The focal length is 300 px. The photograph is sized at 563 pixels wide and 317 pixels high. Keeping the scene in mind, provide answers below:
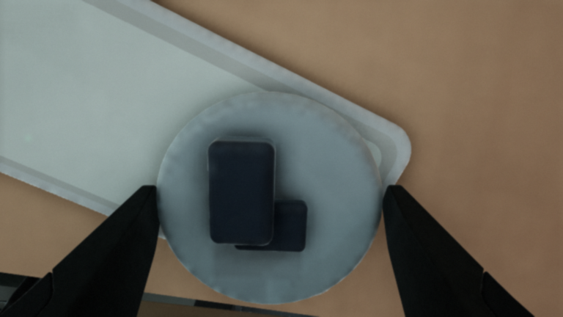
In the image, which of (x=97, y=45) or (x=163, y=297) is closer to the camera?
(x=97, y=45)

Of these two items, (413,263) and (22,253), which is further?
(22,253)

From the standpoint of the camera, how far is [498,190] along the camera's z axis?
132mm

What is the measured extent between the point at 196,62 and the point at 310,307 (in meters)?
0.121

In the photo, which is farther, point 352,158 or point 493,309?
point 352,158

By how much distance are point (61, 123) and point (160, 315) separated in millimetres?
170

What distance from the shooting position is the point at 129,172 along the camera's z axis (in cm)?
11.9

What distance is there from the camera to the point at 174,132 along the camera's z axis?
0.115 metres

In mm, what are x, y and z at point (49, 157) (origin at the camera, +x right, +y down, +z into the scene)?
(-89, 0, 117)

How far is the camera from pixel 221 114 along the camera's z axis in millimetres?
88

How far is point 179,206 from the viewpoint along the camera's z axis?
0.312 ft

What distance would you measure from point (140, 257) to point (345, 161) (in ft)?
0.217

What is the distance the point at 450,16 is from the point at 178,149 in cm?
10.9

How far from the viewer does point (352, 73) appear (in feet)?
0.390

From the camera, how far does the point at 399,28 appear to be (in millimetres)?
115

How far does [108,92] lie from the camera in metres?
0.111

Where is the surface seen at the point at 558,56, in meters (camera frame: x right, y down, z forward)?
(0.107, -0.039, 0.118)
